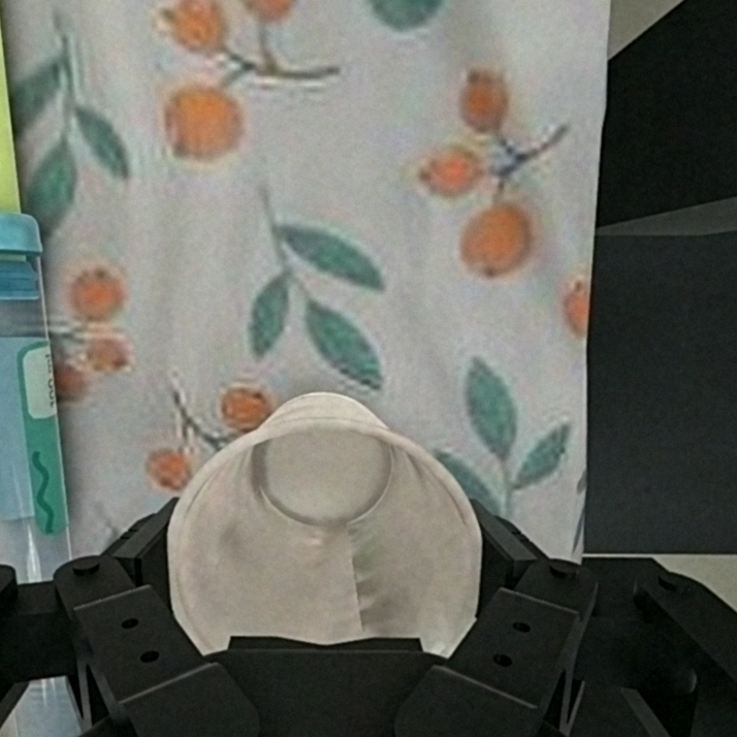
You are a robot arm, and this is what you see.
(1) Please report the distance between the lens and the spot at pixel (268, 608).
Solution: About 0.151 m.
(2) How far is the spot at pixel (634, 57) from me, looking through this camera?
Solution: About 0.473 m.
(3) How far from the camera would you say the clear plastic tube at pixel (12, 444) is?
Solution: About 0.189 m.
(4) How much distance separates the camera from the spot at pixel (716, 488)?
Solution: About 0.859 m.
